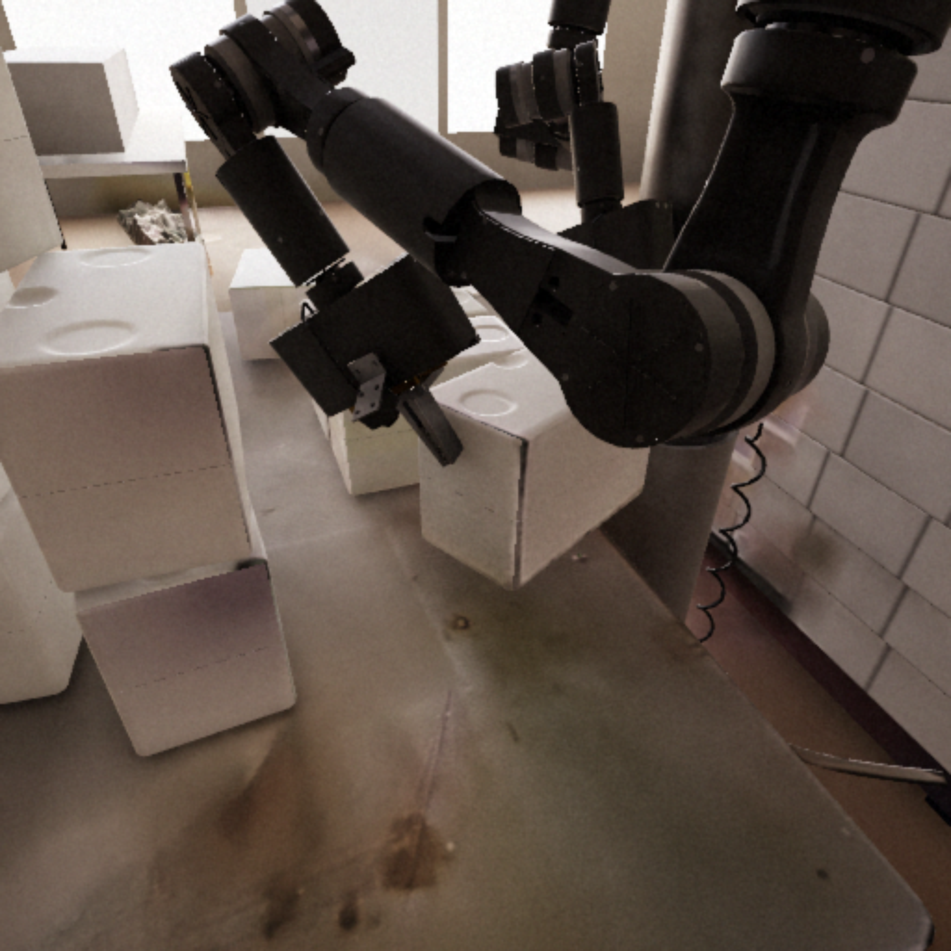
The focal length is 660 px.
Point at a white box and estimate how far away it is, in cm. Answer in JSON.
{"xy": [461, 526], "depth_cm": 58.6}
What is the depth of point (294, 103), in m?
0.41
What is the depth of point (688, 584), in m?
0.94
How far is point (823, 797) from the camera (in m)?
0.48
